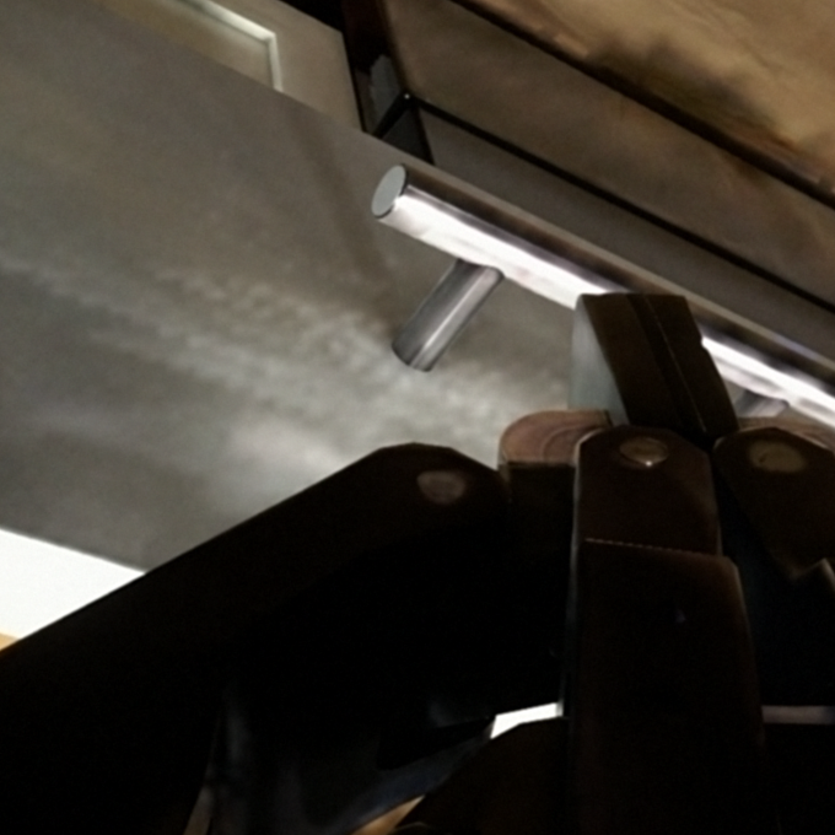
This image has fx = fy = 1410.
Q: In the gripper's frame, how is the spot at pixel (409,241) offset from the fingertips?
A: left by 0.026 meters, down by 0.039 meters, forward by 0.144 meters
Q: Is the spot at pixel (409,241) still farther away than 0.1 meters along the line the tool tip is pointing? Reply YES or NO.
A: YES
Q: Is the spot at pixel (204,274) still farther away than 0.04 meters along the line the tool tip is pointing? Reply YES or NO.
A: YES
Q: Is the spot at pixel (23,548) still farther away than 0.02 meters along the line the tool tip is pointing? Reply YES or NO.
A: NO
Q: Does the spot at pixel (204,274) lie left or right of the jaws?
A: left
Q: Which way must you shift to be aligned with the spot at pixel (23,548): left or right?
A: left
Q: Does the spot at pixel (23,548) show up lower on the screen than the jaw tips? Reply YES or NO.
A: YES
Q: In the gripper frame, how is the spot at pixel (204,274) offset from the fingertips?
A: left by 0.064 meters, down by 0.024 meters, forward by 0.088 meters
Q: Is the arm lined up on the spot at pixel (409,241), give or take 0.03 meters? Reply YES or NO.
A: NO
